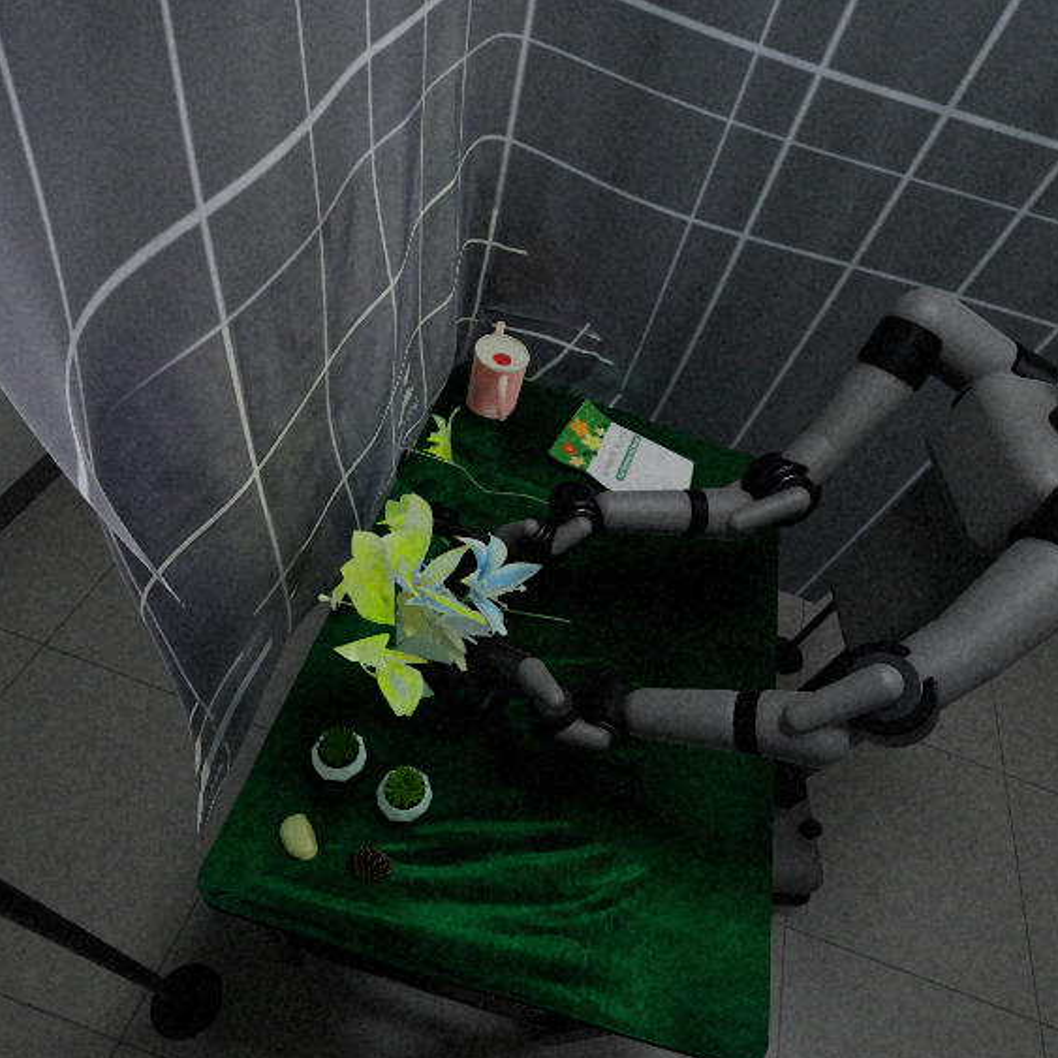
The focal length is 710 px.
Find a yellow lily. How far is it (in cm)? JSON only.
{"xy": [371, 577], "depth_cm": 68.9}
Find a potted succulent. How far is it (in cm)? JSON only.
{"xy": [393, 793], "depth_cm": 81.9}
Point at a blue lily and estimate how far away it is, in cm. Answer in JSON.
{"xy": [485, 587], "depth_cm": 78.9}
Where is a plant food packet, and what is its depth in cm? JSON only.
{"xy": [649, 466], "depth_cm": 128.6}
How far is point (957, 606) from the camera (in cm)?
65.3
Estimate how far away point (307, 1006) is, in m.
1.337
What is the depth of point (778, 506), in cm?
91.5
